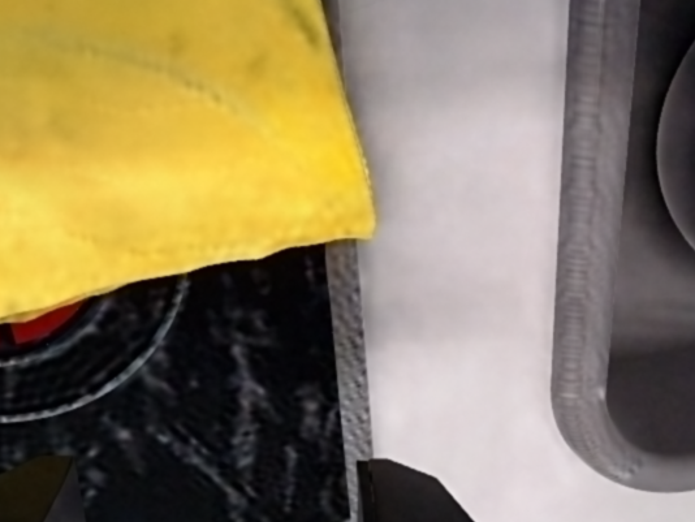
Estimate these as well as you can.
Prompt: What is the distance between the camera and the surface at column 227, row 336? A rough figure will do.
Response: Around 14 cm

Prompt: Given 30 cm, is the surface at column 642, row 443 nearer the camera than that?
Response: Yes

Prompt: How far off is the surface at column 298, row 345 from whoever took this picture? A rough figure will do.
Response: Around 15 cm

Prompt: Which one is deeper in the image, the surface at column 629, row 289 or the surface at column 86, row 505?
Response: The surface at column 629, row 289

